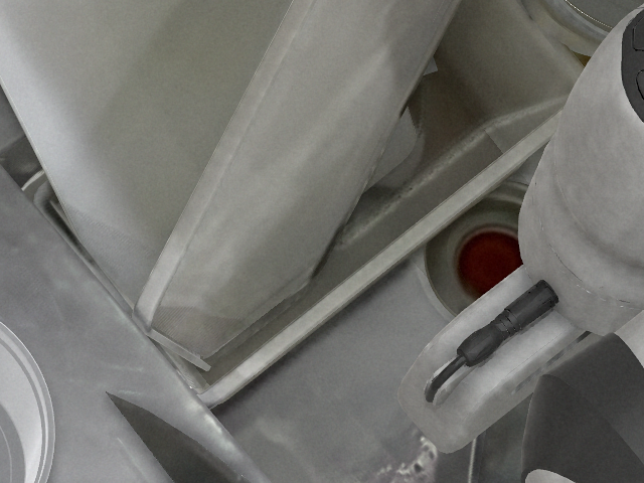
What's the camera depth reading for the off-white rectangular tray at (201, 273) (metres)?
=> Roughly 1.46 m
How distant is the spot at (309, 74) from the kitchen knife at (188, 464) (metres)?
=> Roughly 0.26 m
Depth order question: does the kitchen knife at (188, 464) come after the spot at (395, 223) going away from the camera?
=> No
